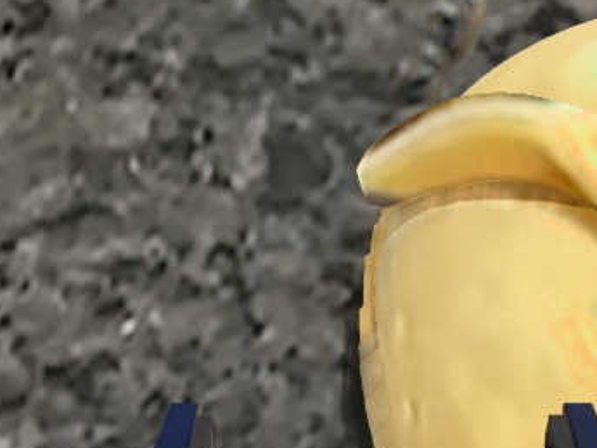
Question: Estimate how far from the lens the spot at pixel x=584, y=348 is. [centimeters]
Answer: 16.9 centimeters

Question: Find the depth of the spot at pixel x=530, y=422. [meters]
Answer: 0.177 meters

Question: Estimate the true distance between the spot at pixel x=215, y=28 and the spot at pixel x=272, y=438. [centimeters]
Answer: 10.4 centimeters

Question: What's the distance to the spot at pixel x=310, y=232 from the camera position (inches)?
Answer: 10.4 inches

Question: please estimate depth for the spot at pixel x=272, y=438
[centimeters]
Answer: 24.7 centimeters

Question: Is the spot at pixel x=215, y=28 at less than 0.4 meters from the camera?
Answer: Yes

